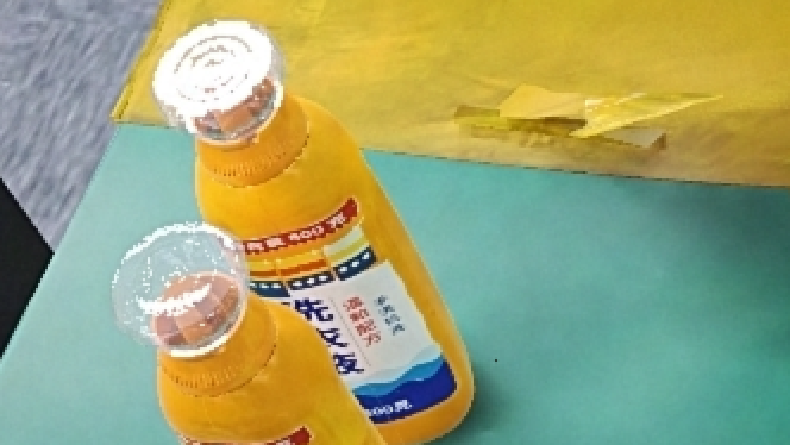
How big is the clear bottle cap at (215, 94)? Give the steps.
Actual span: about 6.4 cm
Edges: (203, 142), (234, 19)
Span in pixels = sqrt((234 - 203)^2 + (142 - 19)^2) = 127 px
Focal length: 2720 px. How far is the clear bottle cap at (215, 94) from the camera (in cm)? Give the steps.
Distance from the camera = focal length * actual span / span in pixels = 2720 * 6.4 / 127 = 137.1 cm
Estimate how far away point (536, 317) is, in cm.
151.4
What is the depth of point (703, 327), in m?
1.474
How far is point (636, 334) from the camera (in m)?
1.485
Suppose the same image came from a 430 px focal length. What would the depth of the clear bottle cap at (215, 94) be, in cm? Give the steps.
Distance from the camera = focal length * actual span / span in pixels = 430 * 6.4 / 127 = 21.7 cm
